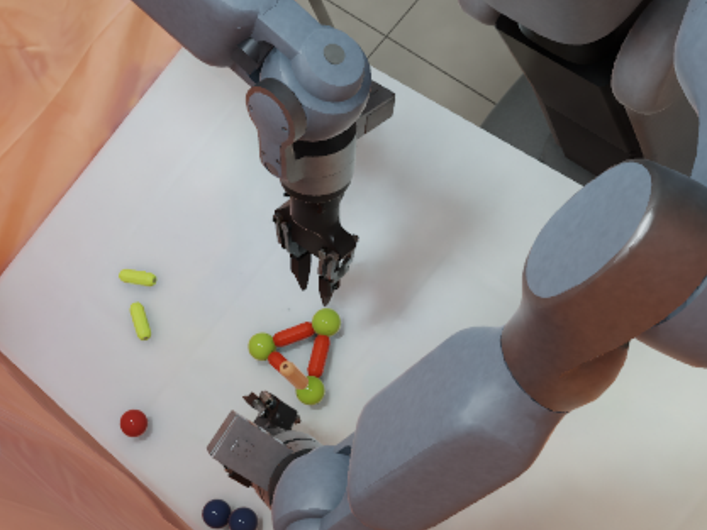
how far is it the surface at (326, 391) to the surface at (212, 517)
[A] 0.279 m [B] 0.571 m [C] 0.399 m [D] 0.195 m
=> [D] 0.195 m
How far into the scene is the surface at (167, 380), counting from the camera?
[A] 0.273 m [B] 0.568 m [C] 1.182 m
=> [C] 1.182 m
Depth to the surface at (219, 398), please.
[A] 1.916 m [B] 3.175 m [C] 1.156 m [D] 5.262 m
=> [C] 1.156 m
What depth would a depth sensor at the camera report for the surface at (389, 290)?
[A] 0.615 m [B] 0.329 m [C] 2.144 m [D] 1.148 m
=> [D] 1.148 m
